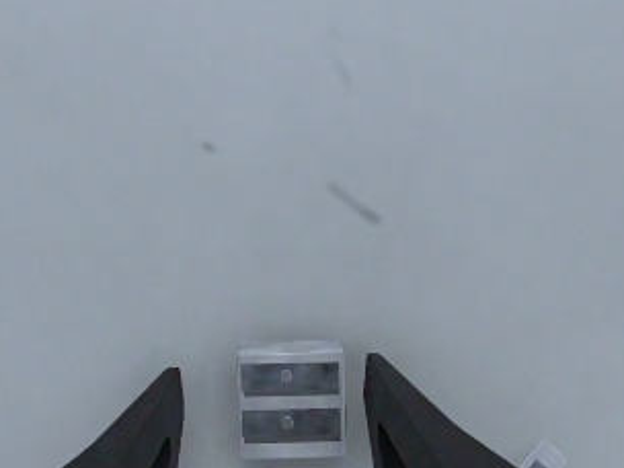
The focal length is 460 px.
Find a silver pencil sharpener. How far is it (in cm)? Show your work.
Position in the image: (310, 388)
Endpoints: (238, 400), (344, 398)
Size in pixels = √((344 - 238)² + (400 - 398)²) = 106 px
True size ≈ 2.5 cm
Distance = focal length · true size / size in pixels = 460 · 2.5 / 106 = 10.8 cm
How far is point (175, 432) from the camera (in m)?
0.103
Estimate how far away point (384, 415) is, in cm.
9.0
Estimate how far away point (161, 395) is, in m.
0.093
